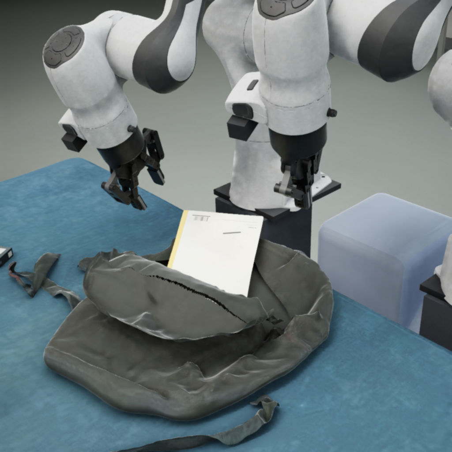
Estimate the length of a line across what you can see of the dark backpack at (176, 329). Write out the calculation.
Actual size ≈ 41.7 cm
Edges: (47, 344), (332, 312)
Size in pixels = √((332 - 47)² + (344 - 312)²) = 287 px
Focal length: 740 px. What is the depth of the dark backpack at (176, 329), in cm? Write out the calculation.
Distance from the camera = focal length × actual size / size in pixels = 740 × 41.7 / 287 = 107.5 cm
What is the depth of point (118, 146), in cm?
115.7
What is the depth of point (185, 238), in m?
1.27
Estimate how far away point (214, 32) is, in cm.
135.6
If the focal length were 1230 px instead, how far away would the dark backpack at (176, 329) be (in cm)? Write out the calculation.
Distance from the camera = focal length × actual size / size in pixels = 1230 × 41.7 / 287 = 178.7 cm
